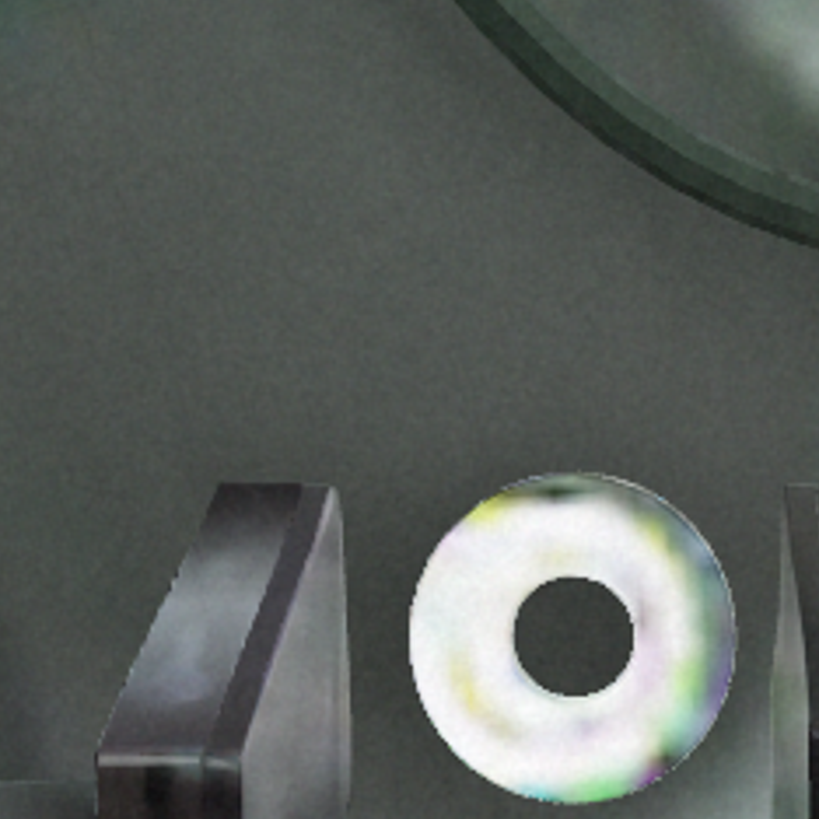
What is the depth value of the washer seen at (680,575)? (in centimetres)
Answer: Around 14.8 cm.
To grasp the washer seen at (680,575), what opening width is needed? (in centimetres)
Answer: Around 2.2 cm.
